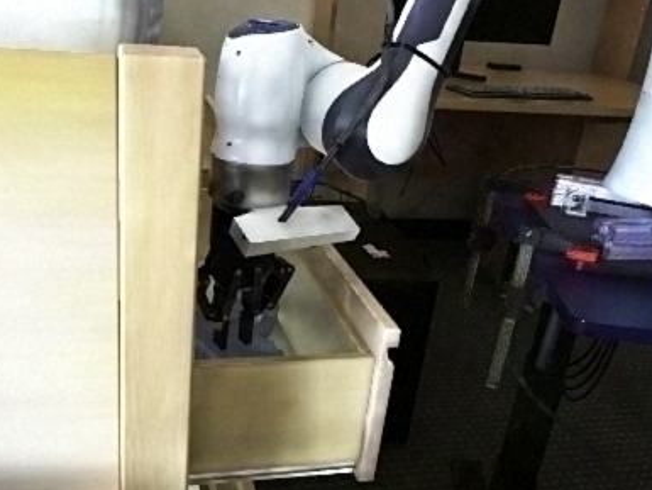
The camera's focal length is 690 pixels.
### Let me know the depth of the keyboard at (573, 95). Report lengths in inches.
Its depth is about 86.2in.

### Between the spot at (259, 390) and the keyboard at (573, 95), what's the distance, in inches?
Estimated: 70.2in.

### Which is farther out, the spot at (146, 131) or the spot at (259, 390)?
That would be the spot at (259, 390).

